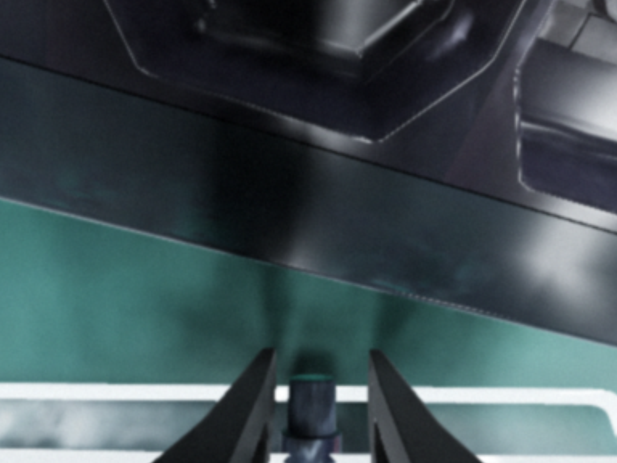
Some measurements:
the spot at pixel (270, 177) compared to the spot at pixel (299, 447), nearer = the spot at pixel (270, 177)
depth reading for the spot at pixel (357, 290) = 10.3 cm
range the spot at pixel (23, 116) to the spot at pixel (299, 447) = 8.8 cm
